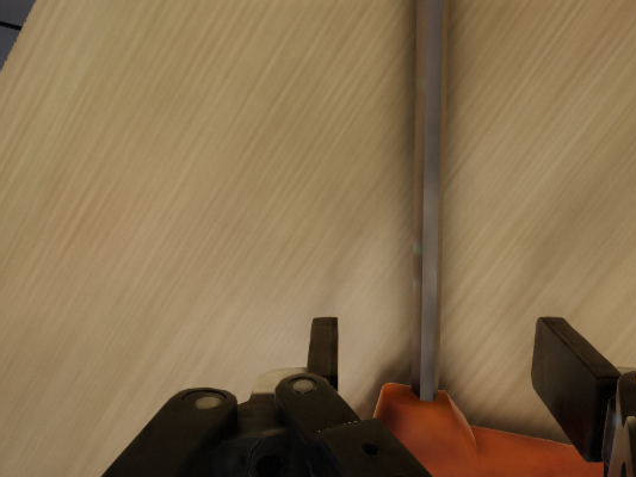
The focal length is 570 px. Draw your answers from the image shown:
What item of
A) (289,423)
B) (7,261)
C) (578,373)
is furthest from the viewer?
(7,261)

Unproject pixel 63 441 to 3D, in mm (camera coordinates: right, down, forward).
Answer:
(-86, 69, 197)

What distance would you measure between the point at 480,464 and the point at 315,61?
132mm

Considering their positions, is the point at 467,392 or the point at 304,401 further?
the point at 467,392

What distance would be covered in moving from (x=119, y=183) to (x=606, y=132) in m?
0.147

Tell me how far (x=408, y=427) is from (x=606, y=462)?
6.3 cm

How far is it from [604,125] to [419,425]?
0.106m

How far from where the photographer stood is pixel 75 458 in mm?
198

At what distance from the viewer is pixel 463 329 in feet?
0.603

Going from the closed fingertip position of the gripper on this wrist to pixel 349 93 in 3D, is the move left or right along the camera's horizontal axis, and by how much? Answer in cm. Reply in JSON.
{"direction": "left", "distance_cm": 2.4}

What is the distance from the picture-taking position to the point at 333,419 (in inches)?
4.07

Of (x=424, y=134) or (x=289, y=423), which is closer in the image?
(x=289, y=423)

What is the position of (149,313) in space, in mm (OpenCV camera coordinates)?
(-54, 24, 184)

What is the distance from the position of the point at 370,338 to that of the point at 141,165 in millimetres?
89

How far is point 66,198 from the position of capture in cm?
17.5

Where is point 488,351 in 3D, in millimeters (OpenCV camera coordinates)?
(56, 37, 186)

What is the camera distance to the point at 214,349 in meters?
0.187

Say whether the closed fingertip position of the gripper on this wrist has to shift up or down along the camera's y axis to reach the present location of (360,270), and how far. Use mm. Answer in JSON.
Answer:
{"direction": "up", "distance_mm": 21}

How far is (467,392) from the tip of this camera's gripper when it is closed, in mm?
37

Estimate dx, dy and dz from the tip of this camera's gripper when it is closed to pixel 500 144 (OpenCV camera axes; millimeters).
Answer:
(21, -59, 3)

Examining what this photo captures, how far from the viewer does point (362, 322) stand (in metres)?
0.184

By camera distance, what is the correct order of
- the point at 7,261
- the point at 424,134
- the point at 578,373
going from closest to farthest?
the point at 578,373, the point at 424,134, the point at 7,261

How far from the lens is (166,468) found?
0.090m

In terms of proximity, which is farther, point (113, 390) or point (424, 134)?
point (113, 390)

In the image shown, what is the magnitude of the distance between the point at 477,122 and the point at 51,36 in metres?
0.124

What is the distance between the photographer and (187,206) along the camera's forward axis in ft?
0.574

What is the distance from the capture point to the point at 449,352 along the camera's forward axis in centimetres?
18.6
